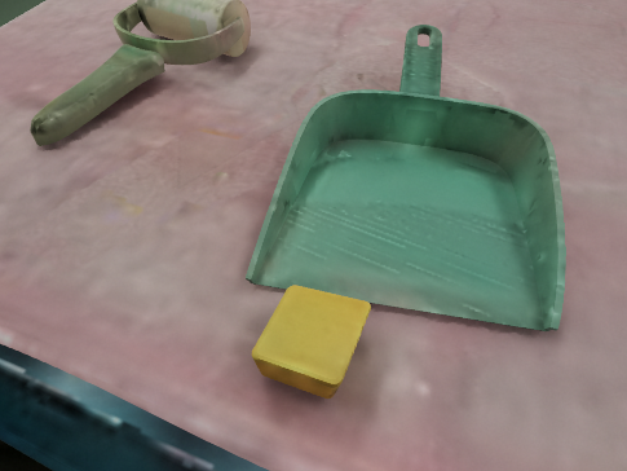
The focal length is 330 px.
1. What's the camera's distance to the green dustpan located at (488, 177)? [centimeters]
20.6
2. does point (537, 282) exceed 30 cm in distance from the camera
No
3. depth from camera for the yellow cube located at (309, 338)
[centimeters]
12.0
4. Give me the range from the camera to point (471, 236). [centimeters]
17.9
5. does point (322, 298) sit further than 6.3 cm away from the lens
Yes
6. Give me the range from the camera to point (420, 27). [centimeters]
24.3
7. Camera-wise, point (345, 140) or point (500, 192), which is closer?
point (500, 192)
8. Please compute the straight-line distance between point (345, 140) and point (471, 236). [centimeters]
10.4
